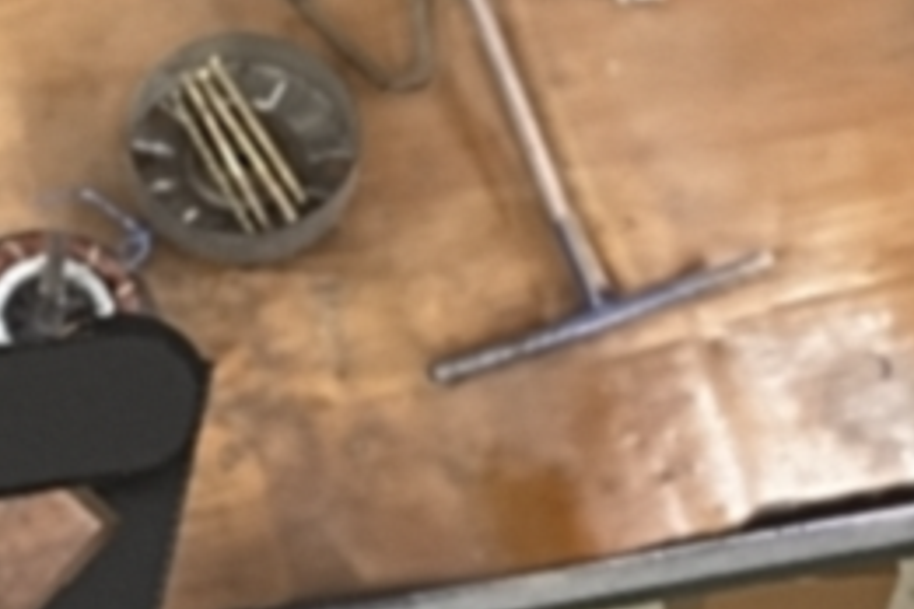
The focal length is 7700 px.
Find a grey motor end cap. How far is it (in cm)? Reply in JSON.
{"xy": [176, 197], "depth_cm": 465.5}
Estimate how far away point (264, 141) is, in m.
4.653
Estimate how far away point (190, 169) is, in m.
4.658
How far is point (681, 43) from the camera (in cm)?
469.9
